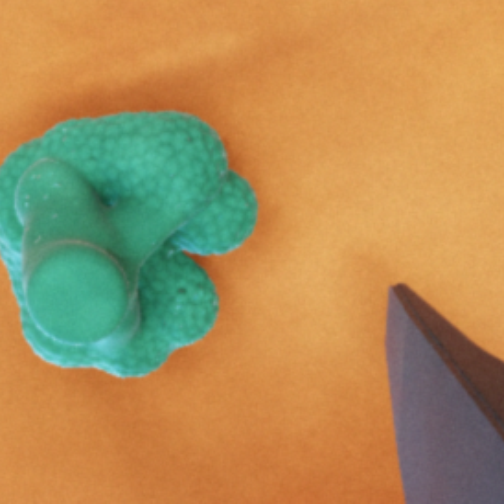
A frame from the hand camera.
Query: Along the gripper's pointing direction, how far is the fingertip plane from the green broccoli, in inches?
Result: around 0.3 in
Query: Does the TCP fall short of point column 475, row 105 after 0.94 in along its heading?
Result: yep
Query: How far should you strafe to line up with the green broccoli, in inches?
Result: left: 0.3 in
Query: In the end effector frame, what up/down move lines me up with the green broccoli, in inches?
Result: up: 0.6 in
Query: pointing at point column 475, row 105: required horizontal and vertical move
Report lengths in inches.
Result: right: 2.4 in / up: 1.2 in
